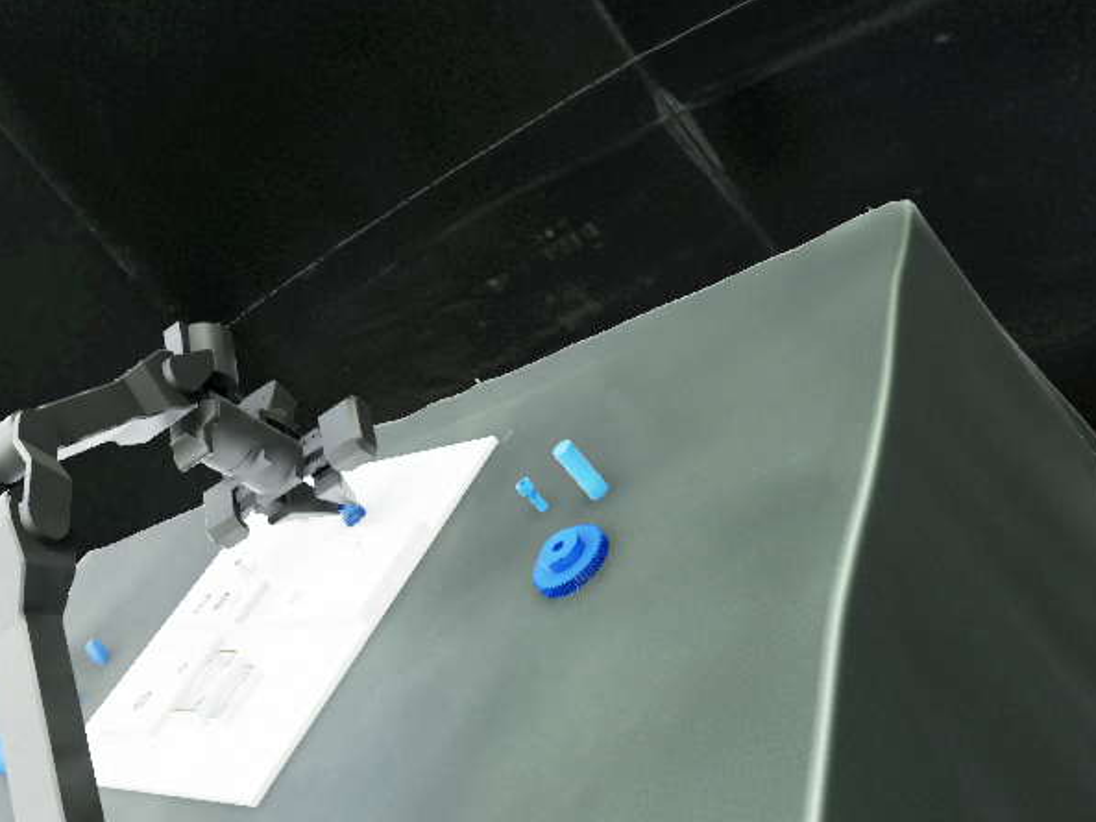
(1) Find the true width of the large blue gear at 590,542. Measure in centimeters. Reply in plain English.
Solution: A grasp on the large blue gear at 590,542 requires a jaw opening of about 6.2 centimetres.
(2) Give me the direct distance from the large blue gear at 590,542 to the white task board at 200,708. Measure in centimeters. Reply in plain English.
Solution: The real-world distance between the large blue gear at 590,542 and the white task board at 200,708 is approximately 40.2 centimetres.
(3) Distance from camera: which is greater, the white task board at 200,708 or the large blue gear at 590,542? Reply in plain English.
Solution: In terms of distance to the camera, between the white task board at 200,708 and the large blue gear at 590,542 the larger belongs to the white task board.
